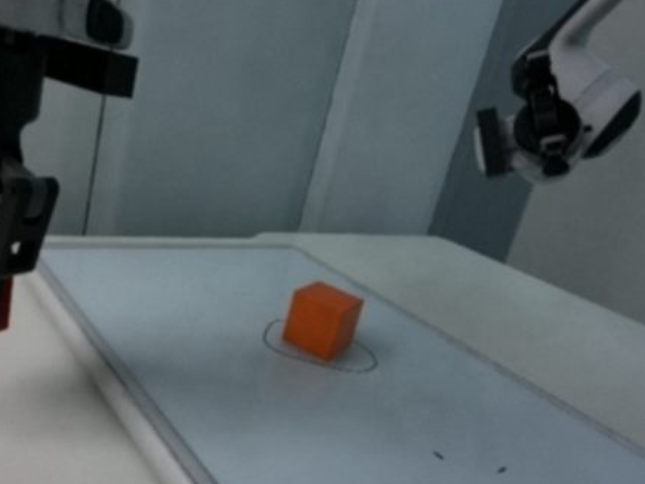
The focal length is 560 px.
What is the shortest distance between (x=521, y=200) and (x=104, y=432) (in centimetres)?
137.2

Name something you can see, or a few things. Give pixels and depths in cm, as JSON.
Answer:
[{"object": "orange cube", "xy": [336, 318], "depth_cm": 48.4}]

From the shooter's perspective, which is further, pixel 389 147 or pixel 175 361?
pixel 389 147

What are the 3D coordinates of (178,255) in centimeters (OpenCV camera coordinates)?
(-17.4, 1.6, 65.7)

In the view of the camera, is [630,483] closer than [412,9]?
Yes

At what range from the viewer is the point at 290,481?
1.098 ft

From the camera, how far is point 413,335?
0.615 meters

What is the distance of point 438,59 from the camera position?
3.648 ft

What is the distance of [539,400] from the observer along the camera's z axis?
1.784 ft

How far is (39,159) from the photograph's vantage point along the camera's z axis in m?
0.678

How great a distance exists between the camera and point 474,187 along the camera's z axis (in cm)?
135.8

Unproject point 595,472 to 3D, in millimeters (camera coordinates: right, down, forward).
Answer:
(205, 175, 447)

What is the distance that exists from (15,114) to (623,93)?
76.5 centimetres

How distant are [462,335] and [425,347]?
12.2cm

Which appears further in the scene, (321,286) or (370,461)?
(321,286)

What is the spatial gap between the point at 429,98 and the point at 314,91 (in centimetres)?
30.4

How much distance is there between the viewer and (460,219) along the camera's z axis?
1.372m

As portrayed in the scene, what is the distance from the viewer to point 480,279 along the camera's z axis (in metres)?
0.982
